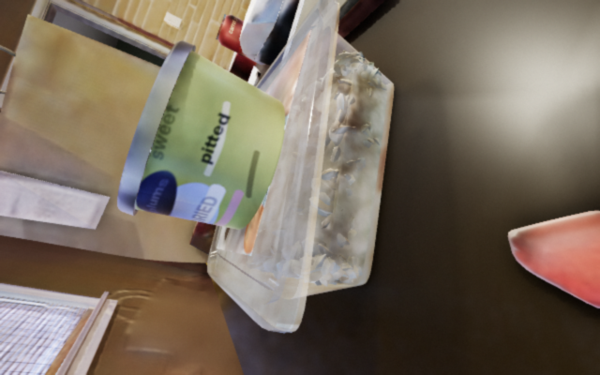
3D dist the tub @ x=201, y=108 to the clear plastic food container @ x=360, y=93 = 9 cm
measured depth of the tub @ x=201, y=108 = 14 cm
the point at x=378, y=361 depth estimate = 14 cm
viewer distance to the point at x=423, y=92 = 17 cm
